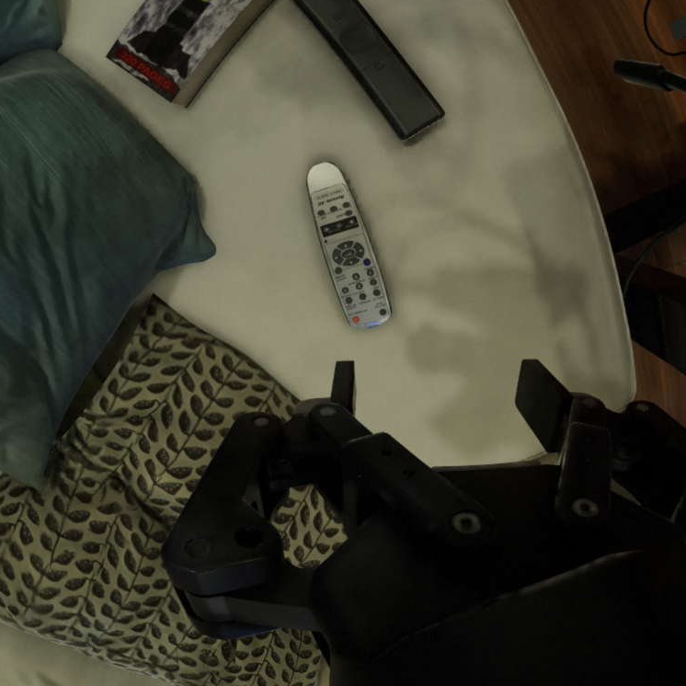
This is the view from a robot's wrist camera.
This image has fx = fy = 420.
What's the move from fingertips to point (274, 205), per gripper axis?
Left: 11.2 centimeters / up: 6.2 centimeters / forward: 25.1 centimeters
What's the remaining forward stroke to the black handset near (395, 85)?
22.0 centimeters
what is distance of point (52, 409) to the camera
30.2 centimeters
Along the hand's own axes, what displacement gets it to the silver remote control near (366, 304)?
Left: 2.3 centimeters / down: 3.5 centimeters / forward: 23.6 centimeters
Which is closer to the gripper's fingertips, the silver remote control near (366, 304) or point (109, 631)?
The silver remote control near (366, 304)
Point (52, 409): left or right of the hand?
Left
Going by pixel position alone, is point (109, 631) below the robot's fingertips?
Yes
